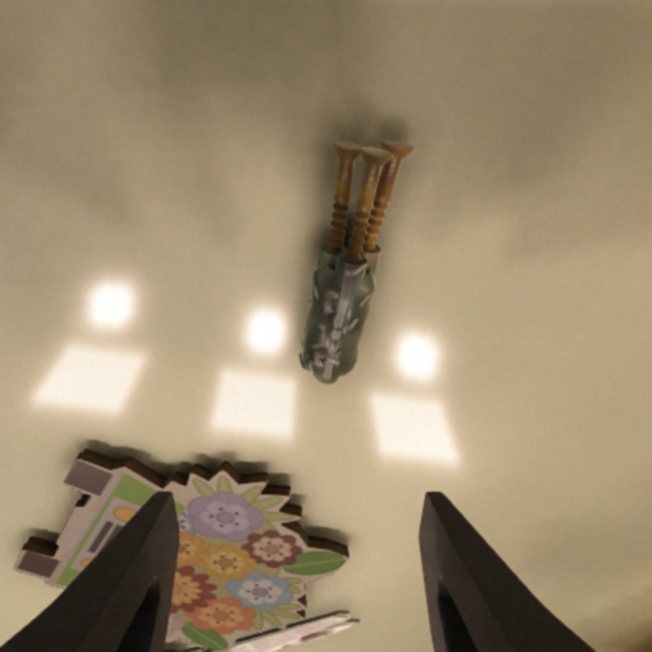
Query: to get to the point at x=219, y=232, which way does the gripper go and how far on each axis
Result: left by 0.8 inches, up by 1.4 inches, forward by 2.3 inches
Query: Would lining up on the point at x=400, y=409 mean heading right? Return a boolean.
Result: true
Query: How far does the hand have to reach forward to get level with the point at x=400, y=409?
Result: about 2.4 inches
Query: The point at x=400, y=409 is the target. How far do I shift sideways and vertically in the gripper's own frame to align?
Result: right by 1.3 inches, down by 0.9 inches
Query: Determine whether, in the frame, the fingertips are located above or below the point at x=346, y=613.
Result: above
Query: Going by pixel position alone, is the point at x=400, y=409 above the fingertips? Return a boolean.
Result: true
